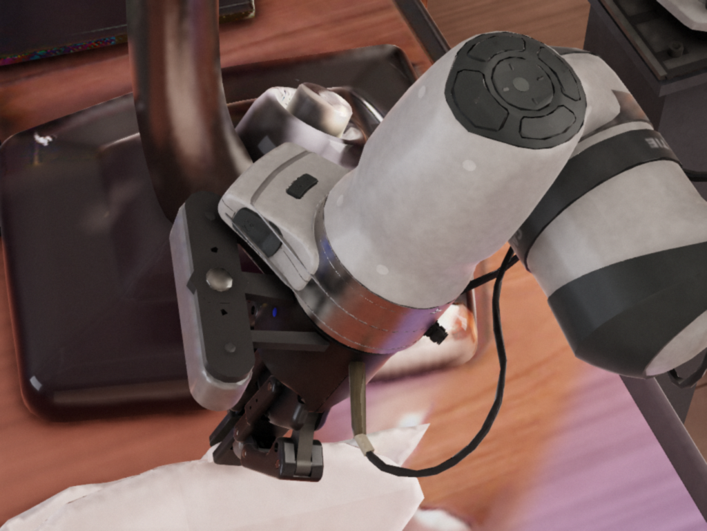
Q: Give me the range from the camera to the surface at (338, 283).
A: 85.0 centimeters
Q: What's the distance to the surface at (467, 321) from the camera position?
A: 117.4 centimeters
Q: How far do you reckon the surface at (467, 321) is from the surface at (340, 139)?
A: 15.9 centimeters
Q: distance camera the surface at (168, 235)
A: 116.9 centimeters
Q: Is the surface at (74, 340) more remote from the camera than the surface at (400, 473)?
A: yes
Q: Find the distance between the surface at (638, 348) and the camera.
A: 82.6 centimeters
